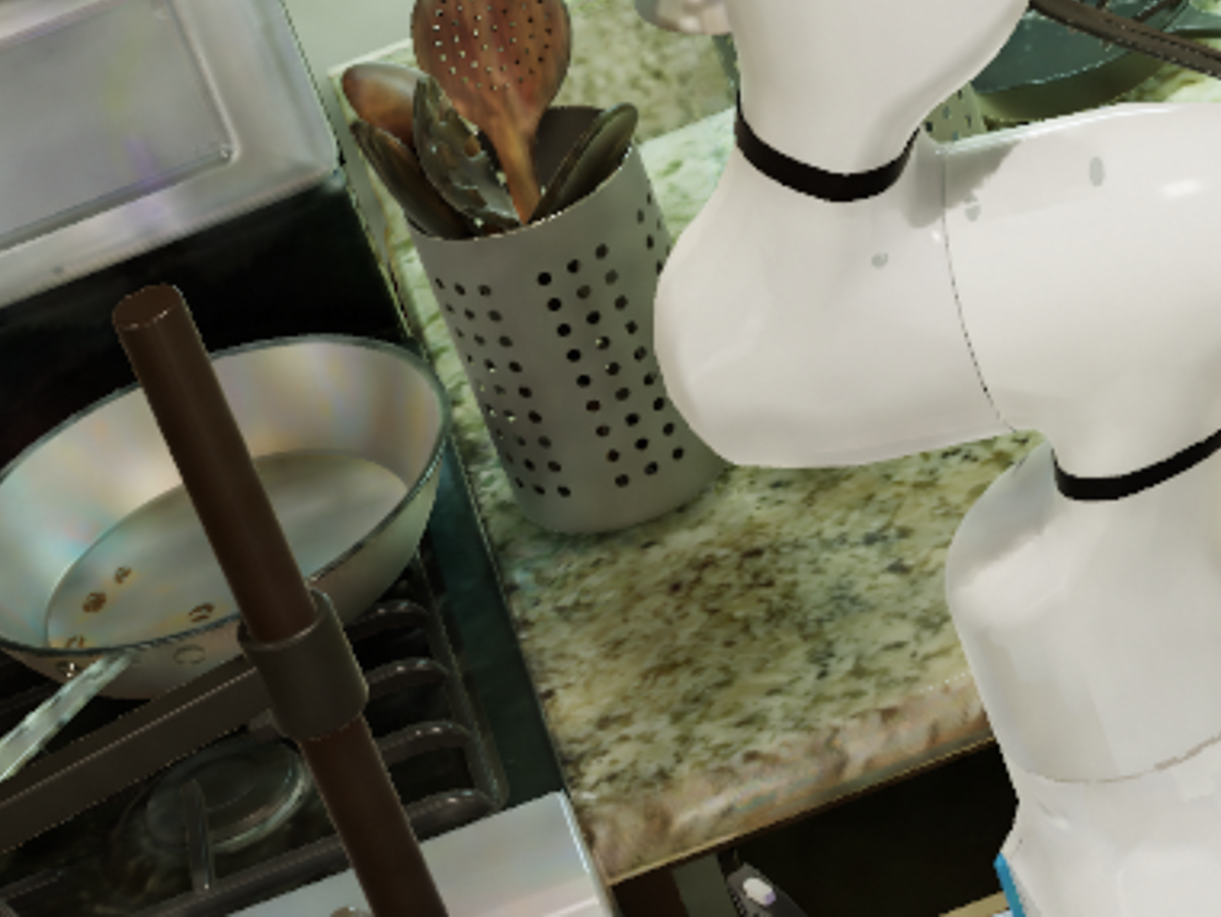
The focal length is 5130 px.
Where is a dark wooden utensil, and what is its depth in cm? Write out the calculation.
Pixel: (398, 168)
Endpoints: (362, 122), (449, 236)
Apparent size = √((449 - 362)² + (236 - 122)²) = 143 px
Physical size ≈ 7.0 cm
Depth = focal length · physical size / apparent size = 5130 · 7.0 / 143 = 251.1 cm
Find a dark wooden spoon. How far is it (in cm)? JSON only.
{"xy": [610, 142], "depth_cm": 247.0}
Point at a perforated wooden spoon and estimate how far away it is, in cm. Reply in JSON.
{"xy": [543, 65], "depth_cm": 253.3}
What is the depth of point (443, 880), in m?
2.307
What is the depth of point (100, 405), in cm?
265.6
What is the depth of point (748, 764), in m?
2.331
